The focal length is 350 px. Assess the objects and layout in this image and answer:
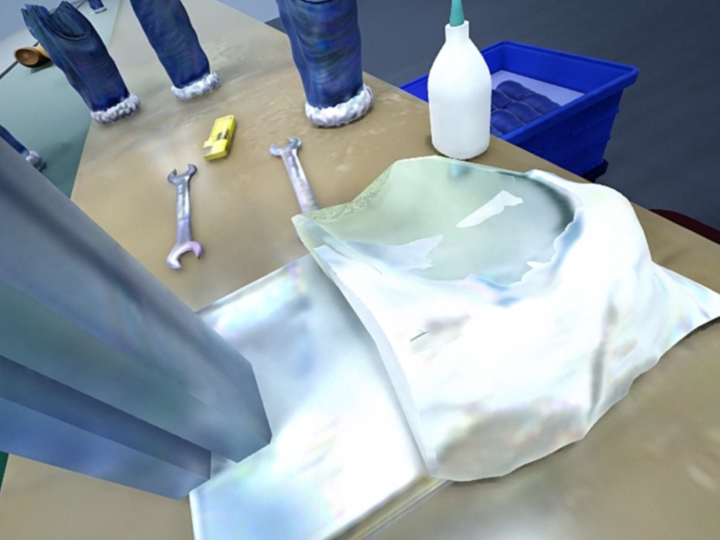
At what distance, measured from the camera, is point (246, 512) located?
0.136 metres

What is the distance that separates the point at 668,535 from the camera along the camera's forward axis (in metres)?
0.115

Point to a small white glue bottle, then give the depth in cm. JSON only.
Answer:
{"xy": [452, 98], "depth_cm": 24.6}

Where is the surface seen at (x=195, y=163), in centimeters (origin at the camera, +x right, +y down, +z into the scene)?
(-17.8, -11.5, 38.5)

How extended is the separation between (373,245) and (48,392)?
0.125 m

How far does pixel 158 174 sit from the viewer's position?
15.29 inches

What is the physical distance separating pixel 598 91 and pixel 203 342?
1066 millimetres

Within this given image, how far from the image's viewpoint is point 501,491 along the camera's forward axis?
13.2 centimetres

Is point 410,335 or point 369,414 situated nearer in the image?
point 410,335

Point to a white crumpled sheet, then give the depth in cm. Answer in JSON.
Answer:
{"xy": [471, 375], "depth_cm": 10.9}

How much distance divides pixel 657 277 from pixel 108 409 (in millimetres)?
204

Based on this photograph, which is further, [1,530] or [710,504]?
[1,530]

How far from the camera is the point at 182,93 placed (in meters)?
0.532

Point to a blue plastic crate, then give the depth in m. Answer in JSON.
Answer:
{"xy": [579, 131], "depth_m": 0.934}

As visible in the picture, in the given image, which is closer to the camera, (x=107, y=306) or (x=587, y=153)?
(x=107, y=306)

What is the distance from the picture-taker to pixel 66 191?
16.86 inches

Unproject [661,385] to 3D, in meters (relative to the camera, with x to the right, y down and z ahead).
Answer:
(0.124, 0.047, 0.144)

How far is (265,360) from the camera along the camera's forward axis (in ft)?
0.593

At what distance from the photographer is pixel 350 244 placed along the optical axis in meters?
0.167

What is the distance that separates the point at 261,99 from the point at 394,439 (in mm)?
471

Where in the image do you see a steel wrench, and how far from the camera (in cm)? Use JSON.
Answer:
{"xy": [183, 244], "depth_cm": 28.0}
